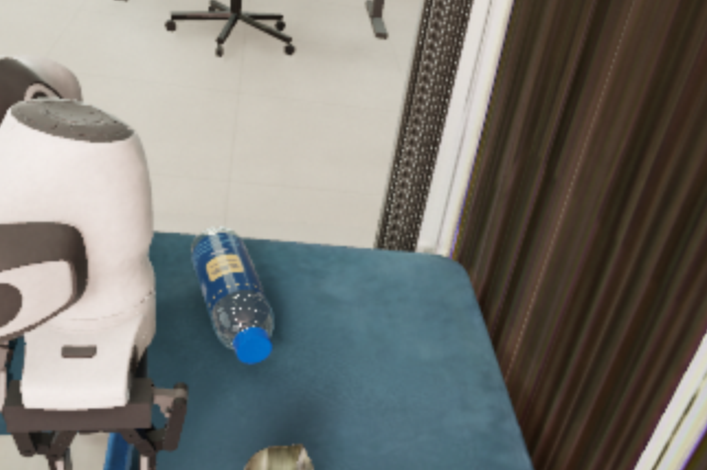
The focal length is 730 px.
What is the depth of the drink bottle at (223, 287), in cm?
84.7
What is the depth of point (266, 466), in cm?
67.6
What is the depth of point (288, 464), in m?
0.679
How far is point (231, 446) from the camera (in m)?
0.751
